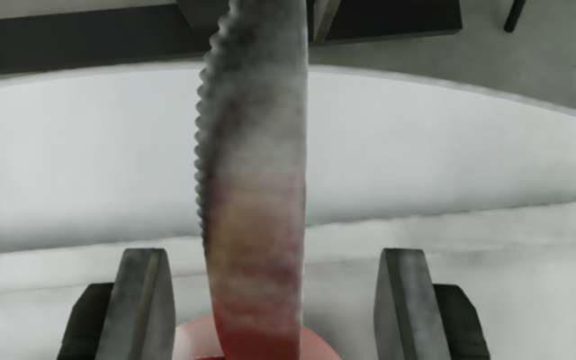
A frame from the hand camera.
> Does reaching the spot at pixel (311, 203) mean moving the hand left or right?
right
> What's the spacing between the jaw tips and the spot at pixel (470, 195)?
~5 inches
> Would the hand remain short of the spot at pixel (311, 203) following a 2.4 inches forward move along its axis?
yes
> do i go right to grab the spot at pixel (178, 166)?
no
> how far forward along the tool axis is the spot at pixel (178, 166) relative to the finger tips
~4 inches
